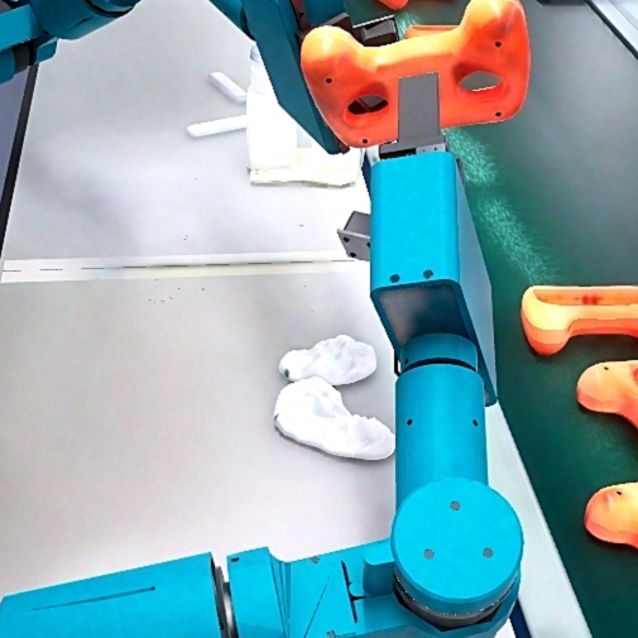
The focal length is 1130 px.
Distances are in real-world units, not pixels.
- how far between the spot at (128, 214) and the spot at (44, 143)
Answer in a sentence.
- The spot at (128, 214) and the spot at (44, 143) are 0.193 m apart.
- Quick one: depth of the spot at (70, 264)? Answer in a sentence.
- The range from the camera to the spot at (70, 264) is 1.082 m.
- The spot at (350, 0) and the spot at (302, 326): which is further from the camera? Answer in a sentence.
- In terms of distance to the camera, between the spot at (350, 0) and the spot at (302, 326) the larger belongs to the spot at (350, 0).
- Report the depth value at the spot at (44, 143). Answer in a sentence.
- Measured from the camera, the spot at (44, 143) is 1.292 m away.
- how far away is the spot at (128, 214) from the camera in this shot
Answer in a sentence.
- From the lens, the spot at (128, 214) is about 1.166 m away.
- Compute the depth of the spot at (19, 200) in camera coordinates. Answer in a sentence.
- The estimated depth of the spot at (19, 200) from the camera is 1.182 m.
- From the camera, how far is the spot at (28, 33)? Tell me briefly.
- The spot at (28, 33) sits 1.127 m from the camera.
